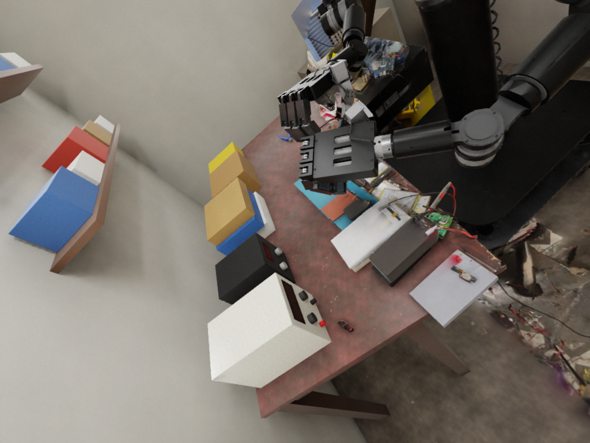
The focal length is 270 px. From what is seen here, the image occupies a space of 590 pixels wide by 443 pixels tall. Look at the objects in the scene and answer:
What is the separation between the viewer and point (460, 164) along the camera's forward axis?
52.2 cm

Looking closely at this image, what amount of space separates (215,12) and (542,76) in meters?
1.67

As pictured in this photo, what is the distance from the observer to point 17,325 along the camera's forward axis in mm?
488

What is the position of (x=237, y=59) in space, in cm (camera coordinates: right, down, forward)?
(-35.5, -99.2, 168.6)

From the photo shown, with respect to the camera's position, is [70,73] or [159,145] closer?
[70,73]

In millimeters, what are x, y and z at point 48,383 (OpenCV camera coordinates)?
(-409, 267, 455)

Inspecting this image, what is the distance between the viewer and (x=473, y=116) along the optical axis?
17.13 inches

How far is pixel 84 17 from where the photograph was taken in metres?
1.31

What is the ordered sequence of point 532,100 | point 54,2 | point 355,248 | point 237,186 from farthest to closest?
point 54,2 > point 237,186 > point 355,248 > point 532,100

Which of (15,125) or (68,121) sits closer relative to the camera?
(15,125)

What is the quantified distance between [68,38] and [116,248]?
3.918ft

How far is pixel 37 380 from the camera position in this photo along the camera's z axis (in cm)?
44.7

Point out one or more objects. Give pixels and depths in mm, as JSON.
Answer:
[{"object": "tan box", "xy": [218, 223], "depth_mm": 889}, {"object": "light grey box", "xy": [436, 297], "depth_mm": 525}, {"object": "orange rectangular plate", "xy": [341, 201], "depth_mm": 769}, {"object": "dark grey box", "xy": [397, 255], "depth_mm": 564}]

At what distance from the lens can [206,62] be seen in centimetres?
162.3

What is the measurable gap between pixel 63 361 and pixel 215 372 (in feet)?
0.89

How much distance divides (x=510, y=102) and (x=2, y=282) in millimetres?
966

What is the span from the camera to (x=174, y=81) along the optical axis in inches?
62.86

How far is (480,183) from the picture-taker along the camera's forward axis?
0.96 meters
